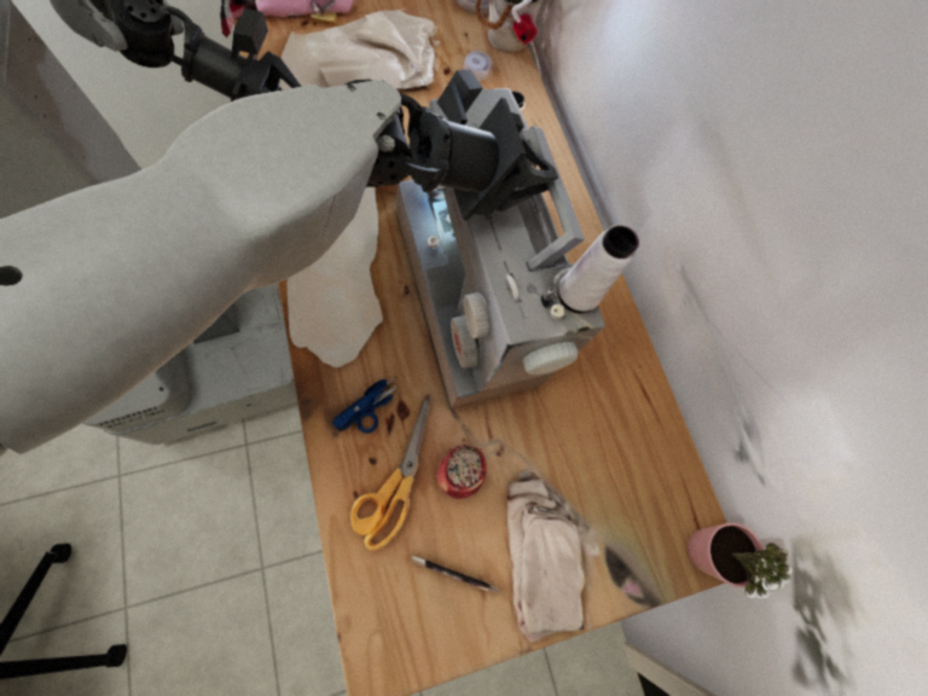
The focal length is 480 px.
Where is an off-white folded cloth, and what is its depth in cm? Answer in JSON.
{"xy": [540, 578], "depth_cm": 67.8}
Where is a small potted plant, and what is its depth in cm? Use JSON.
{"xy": [730, 557], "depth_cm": 68.1}
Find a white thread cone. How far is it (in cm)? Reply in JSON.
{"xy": [587, 291], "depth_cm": 49.1}
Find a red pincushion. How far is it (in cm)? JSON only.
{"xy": [458, 471], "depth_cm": 68.4}
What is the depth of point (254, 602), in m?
1.33
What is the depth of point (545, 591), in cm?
67.4
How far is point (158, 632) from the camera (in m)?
1.28
